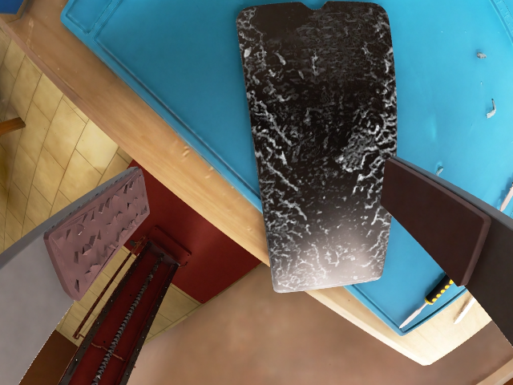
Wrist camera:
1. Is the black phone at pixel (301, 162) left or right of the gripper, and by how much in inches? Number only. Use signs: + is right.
0.7
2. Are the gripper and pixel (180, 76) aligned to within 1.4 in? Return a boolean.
false
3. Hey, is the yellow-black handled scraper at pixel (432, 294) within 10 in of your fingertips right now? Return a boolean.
true
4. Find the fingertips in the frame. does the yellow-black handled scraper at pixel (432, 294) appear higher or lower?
lower
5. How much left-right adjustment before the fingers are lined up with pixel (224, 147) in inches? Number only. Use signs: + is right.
-0.8
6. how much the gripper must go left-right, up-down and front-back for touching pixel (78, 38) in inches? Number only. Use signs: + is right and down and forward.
-4.2, -3.1, 1.5
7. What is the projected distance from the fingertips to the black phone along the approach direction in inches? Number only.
1.1
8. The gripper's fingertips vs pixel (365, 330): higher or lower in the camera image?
higher
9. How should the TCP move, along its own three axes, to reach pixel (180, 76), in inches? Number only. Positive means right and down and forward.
-1.6, -1.7, 1.3
